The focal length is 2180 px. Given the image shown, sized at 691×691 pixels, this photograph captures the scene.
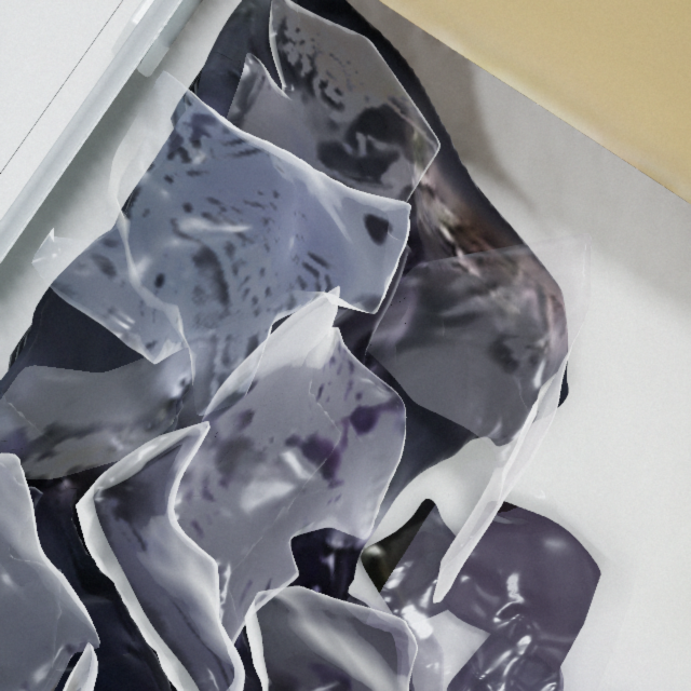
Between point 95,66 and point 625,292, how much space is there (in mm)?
294

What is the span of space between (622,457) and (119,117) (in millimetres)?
307

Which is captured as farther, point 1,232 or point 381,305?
point 381,305

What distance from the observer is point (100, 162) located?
1.062m

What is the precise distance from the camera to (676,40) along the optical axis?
87.7 centimetres

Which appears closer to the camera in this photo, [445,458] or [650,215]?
[445,458]

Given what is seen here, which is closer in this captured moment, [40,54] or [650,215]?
[40,54]

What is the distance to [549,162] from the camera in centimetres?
112.3

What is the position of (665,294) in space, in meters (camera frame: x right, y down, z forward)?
(0.166, -0.027, 1.130)

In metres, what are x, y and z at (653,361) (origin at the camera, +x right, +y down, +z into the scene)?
(0.159, 0.008, 1.124)

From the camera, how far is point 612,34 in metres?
0.884

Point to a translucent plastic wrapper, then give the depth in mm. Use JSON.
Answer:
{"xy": [189, 189], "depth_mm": 867}

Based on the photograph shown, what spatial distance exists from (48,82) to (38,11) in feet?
0.117

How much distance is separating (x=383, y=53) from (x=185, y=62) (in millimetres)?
138

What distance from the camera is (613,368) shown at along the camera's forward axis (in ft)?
3.666

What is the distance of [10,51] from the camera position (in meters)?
1.058

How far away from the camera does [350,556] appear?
102.8 centimetres

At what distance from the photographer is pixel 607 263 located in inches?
44.26
